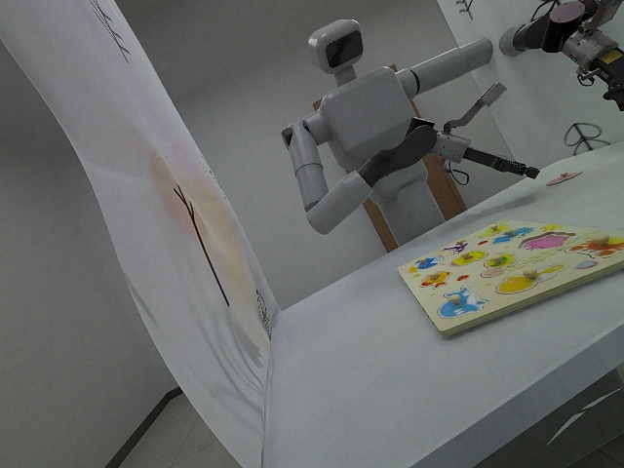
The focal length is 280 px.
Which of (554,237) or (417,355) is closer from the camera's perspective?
(417,355)

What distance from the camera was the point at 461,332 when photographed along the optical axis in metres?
0.278

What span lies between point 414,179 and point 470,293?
59.6cm

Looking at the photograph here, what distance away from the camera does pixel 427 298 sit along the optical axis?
1.209 feet

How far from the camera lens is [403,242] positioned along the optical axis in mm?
898

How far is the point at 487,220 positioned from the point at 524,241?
0.235m

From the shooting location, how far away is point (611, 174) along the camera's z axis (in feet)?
1.678

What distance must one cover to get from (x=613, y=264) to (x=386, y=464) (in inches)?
10.46

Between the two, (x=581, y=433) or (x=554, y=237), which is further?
(x=581, y=433)

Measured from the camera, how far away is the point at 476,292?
0.321 m

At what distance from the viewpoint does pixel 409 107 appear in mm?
837

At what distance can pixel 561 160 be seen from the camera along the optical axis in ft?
2.822

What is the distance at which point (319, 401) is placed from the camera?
0.935 ft

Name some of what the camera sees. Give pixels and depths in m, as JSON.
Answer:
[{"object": "cream wooden puzzle board", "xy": [555, 238], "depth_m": 0.367}]

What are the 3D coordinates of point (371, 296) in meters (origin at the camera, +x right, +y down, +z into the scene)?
(0.111, 0.116, 0.511)

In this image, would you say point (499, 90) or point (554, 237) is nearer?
point (554, 237)

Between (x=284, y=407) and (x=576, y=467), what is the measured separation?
3.200 feet

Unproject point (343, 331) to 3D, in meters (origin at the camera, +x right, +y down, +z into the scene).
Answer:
(0.049, 0.149, 0.425)
